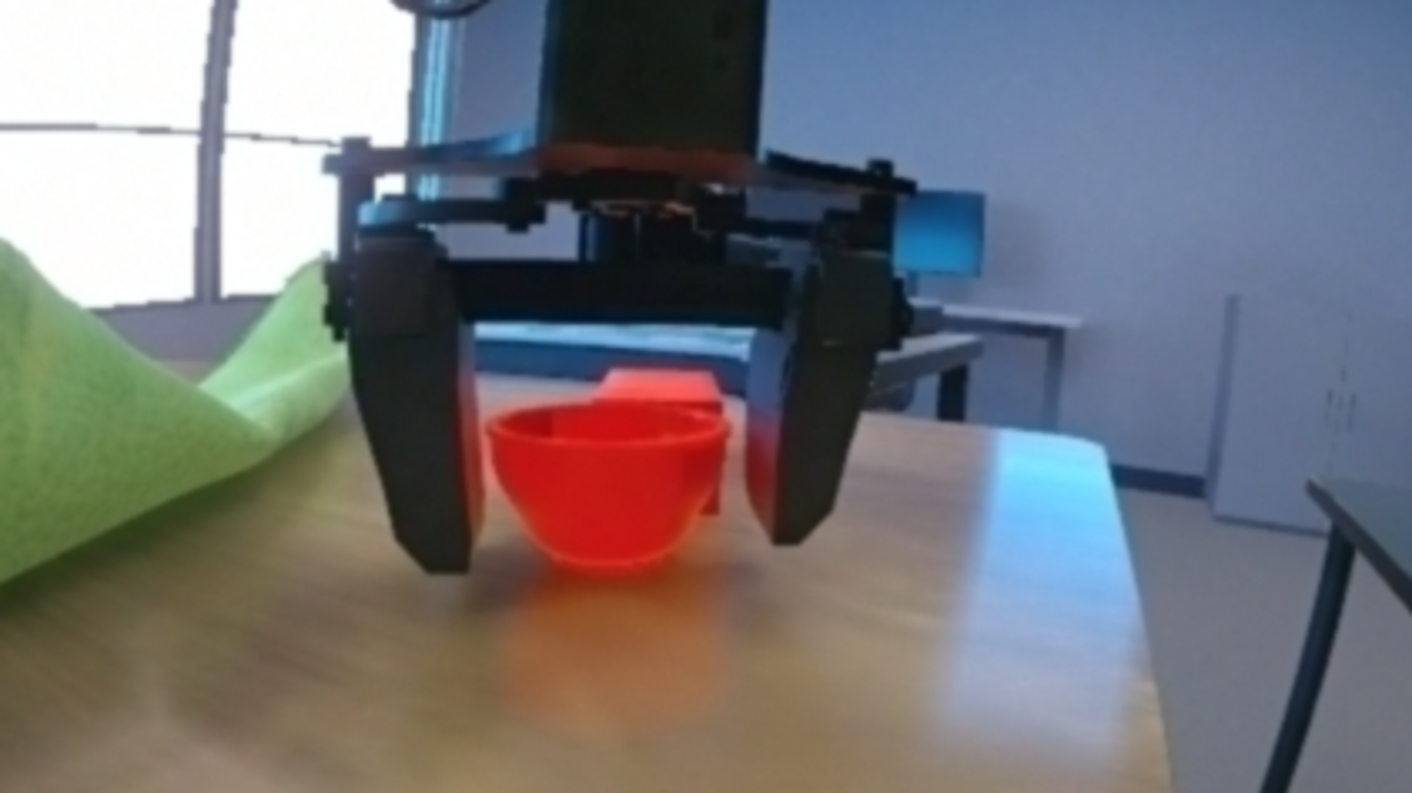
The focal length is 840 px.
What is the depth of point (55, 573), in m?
0.13
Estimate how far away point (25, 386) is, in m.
0.10
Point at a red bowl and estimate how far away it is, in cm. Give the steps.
Location: (597, 486)
Edge pixels: (501, 486), (715, 486)
Apparent size = 715 - 501 = 214 px
Physical size ≈ 3.8 cm
Distance from the camera = focal length * physical size / apparent size = 840 * 3.8 / 214 = 14.9 cm
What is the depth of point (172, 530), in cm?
15.8
